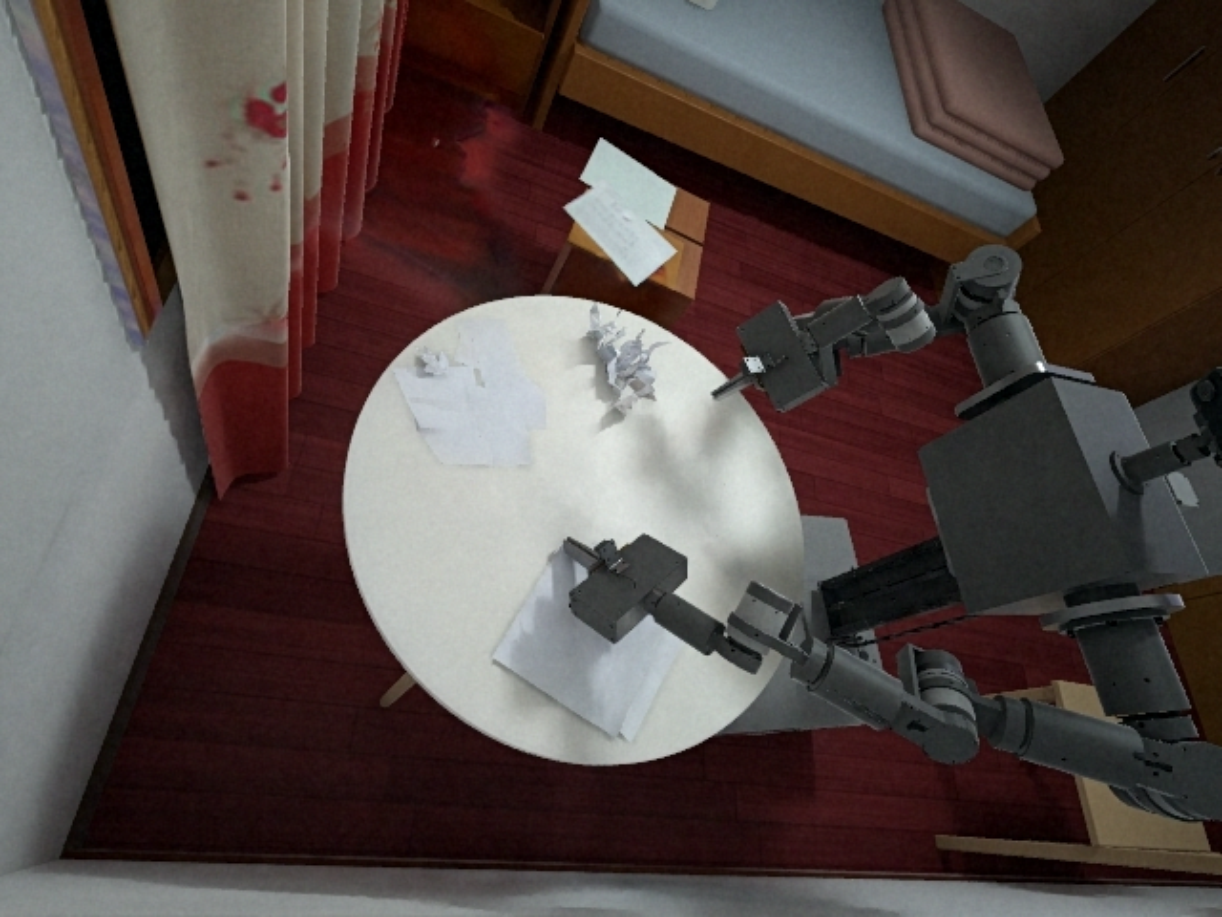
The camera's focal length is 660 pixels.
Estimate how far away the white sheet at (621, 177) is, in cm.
189.5
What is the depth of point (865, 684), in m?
0.784
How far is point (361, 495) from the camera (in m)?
0.929
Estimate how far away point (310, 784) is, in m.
1.401
